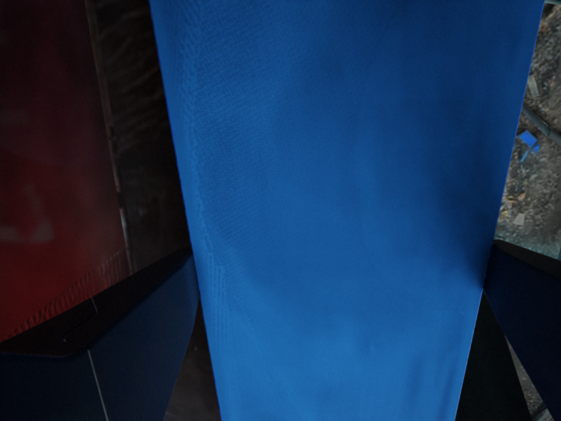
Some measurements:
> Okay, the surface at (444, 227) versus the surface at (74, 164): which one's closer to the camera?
The surface at (444, 227).
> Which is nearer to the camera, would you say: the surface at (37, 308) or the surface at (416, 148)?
The surface at (416, 148).
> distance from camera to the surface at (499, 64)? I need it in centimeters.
8.6 cm.
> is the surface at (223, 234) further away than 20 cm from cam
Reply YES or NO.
NO.
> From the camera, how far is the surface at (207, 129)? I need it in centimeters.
9.2 cm.
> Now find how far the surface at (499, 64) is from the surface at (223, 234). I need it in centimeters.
7.1 cm.
